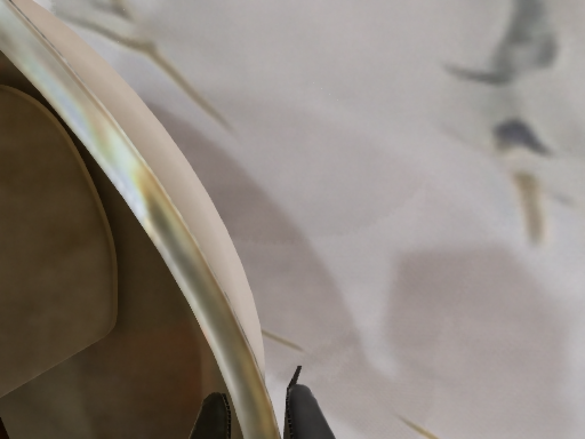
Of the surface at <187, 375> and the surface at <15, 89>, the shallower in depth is the surface at <15, 89>.
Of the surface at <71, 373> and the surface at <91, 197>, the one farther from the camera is the surface at <71, 373>.
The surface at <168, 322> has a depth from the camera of 131 millimeters.
